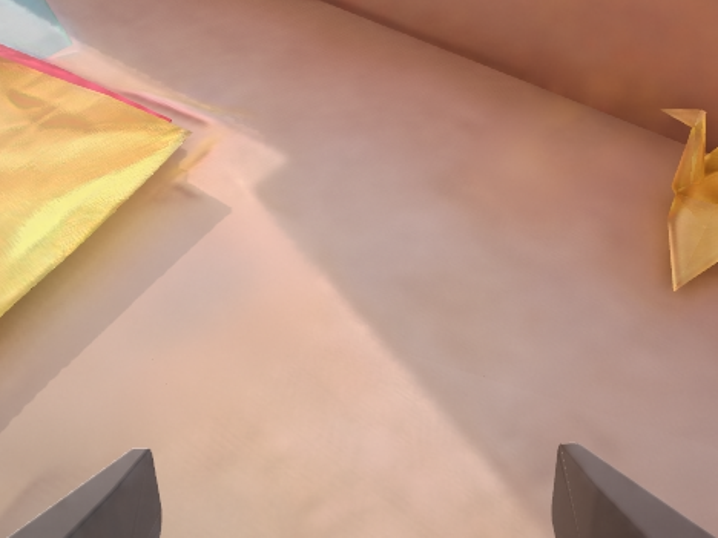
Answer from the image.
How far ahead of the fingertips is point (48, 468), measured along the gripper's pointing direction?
0.100 m

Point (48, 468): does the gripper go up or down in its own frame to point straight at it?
Down

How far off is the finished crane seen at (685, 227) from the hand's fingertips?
0.265 m

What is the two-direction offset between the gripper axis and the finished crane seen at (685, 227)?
Right: 0.145 m; down: 0.050 m

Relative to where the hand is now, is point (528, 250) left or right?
Right

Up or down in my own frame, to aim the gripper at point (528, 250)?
Down

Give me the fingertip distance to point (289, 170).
0.260 m

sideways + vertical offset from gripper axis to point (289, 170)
Left: 0.029 m; down: 0.040 m

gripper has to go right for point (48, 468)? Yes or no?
No

